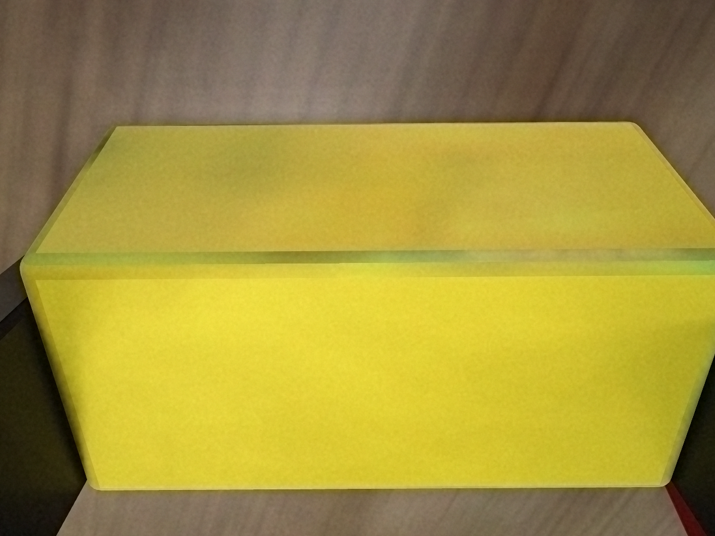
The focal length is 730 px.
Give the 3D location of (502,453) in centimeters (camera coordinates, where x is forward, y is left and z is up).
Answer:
(7.3, -1.4, -1.8)

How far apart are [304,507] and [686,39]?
116 millimetres

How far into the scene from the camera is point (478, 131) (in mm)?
81

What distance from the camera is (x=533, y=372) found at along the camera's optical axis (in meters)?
0.067

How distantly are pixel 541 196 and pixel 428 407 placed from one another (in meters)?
0.022

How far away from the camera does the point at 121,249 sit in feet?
0.202

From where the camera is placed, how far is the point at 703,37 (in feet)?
0.345

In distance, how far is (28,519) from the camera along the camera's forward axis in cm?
6.3

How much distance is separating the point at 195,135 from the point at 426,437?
1.60 inches

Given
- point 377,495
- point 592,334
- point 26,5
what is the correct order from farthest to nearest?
point 377,495
point 26,5
point 592,334

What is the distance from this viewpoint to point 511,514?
0.161 meters

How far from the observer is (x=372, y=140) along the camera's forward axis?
0.260ft

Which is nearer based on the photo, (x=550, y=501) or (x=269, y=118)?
(x=269, y=118)

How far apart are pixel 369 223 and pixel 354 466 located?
0.026 m

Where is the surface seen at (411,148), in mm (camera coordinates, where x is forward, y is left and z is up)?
(78, -6, 13)

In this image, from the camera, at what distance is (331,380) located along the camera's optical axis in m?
0.067

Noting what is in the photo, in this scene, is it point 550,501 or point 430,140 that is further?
point 550,501
